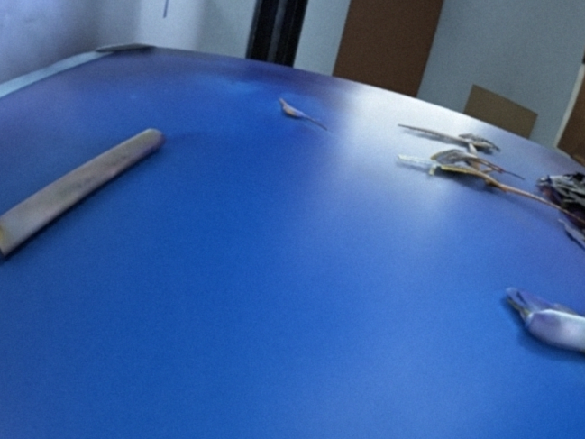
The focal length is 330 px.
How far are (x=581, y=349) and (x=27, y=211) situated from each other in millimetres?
139

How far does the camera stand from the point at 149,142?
3.66 inches

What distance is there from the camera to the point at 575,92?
1.501ft

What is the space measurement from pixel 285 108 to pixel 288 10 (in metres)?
0.503

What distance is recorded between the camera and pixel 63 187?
62 mm

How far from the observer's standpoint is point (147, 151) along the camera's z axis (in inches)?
3.61

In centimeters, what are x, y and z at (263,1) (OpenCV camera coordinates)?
(-4.8, -40.4, 51.2)

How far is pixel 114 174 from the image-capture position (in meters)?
0.078

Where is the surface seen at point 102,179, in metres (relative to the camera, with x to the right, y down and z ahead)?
(-0.048, -0.009, 0.073)

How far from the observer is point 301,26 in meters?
0.566

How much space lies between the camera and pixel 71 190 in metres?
0.063

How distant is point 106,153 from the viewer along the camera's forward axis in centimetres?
8.0

